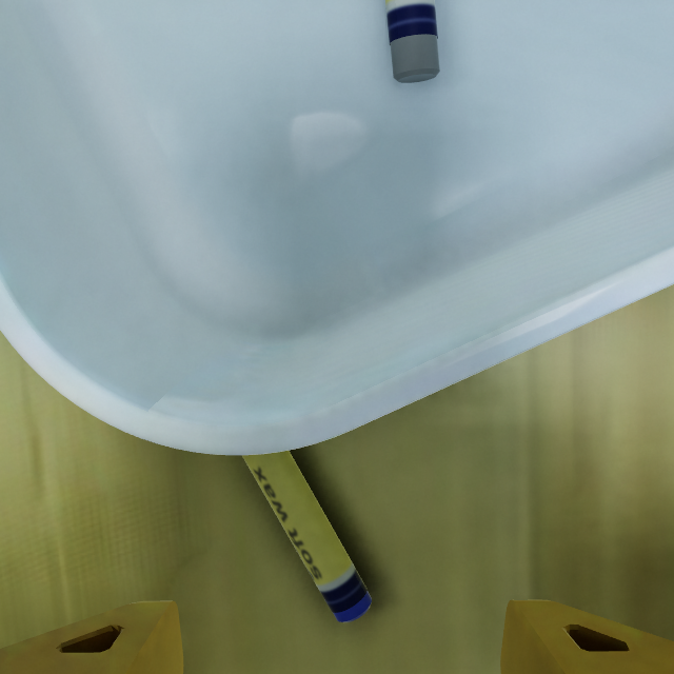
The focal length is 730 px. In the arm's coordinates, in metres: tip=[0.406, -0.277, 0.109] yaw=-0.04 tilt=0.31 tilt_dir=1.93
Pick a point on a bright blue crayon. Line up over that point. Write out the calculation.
Bright blue crayon: at (281, 495)
Spot straight below the gripper: (378, 435)
Error right in the picture ~ -0.022 m
Error up in the picture ~ -0.012 m
Picture right, in the arm's axes = (cos(yaw), sin(yaw)) = (cos(-0.04), sin(-0.04)) = (0.999, -0.040)
Picture up, in the arm's axes = (-sin(yaw), cos(yaw)) = (0.040, 0.999)
Move = error right * picture right + error up * picture up = -0.022 * (0.999, -0.040) + (-0.012) * (0.040, 0.999) = (-0.022, -0.011) m
Goal = tip + move = (0.406, -0.277) + (-0.022, -0.011) = (0.384, -0.288) m
Length of the move = sqrt((-0.022)**2 + (-0.011)**2) = 0.025 m
Already lined up (within 0.02 m)? 0.025 >= 0.02, so no
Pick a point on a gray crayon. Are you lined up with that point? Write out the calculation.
Gray crayon: at (422, 55)
Spot straight below the gripper: (378, 435)
Error right in the picture ~ 0.010 m
Error up in the picture ~ 0.086 m
Picture right, in the arm's axes = (cos(yaw), sin(yaw)) = (cos(-0.04), sin(-0.04)) = (0.999, -0.040)
Picture up, in the arm's axes = (-sin(yaw), cos(yaw)) = (0.040, 0.999)
Move = error right * picture right + error up * picture up = 0.010 * (0.999, -0.040) + 0.086 * (0.040, 0.999) = (0.013, 0.086) m
Goal = tip + move = (0.406, -0.277) + (0.013, 0.086) = (0.419, -0.191) m
Length of the move = sqrt(0.013**2 + 0.086**2) = 0.087 m
Lined up (within 0.02 m)? 0.087 >= 0.02, so no
